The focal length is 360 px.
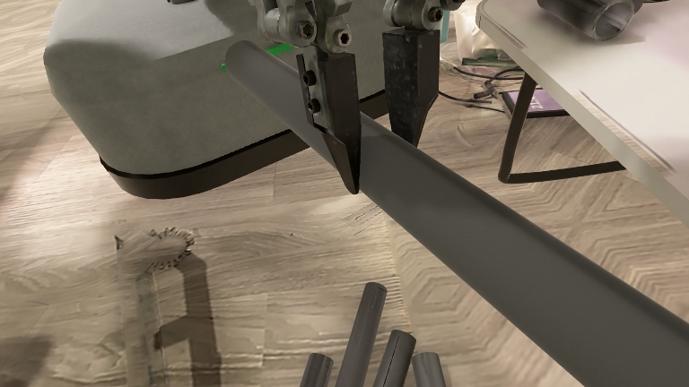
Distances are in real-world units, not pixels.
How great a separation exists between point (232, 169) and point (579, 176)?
512 millimetres

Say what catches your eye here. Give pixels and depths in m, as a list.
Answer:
- dark cable (480, 94): 0.704 m
- long gray pipe (574, 296): 0.093 m
- short gray pipe (321, 375): 0.359 m

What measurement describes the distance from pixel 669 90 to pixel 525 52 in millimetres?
99

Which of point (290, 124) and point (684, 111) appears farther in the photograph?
point (684, 111)

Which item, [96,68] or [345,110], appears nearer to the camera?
[345,110]

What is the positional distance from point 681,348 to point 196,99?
1.576 ft

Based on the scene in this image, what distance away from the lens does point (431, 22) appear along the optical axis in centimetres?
13.2

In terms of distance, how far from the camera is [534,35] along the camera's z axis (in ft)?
1.02

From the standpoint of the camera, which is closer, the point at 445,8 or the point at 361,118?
the point at 445,8

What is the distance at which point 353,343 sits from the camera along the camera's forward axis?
375mm

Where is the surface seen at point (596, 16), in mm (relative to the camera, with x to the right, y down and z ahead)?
(189, -133, 271)

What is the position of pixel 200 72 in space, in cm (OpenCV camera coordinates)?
(-17.6, -14.8, 44.0)

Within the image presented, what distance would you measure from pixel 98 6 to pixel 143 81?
231 mm

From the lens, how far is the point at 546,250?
10.3cm

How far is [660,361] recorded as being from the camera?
0.265ft

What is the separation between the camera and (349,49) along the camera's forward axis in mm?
517

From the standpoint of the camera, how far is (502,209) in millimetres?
116

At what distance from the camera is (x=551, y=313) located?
9.5cm
